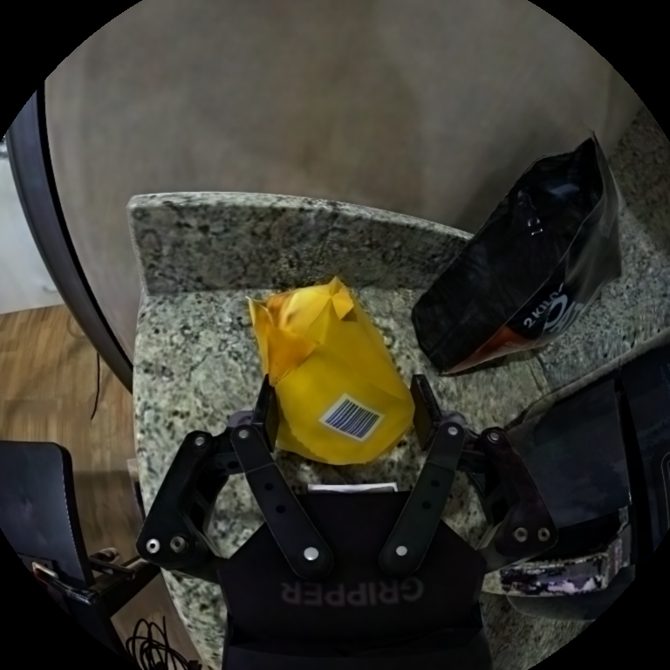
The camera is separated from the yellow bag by 11.1 centimetres.
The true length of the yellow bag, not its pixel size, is 10.6 centimetres.
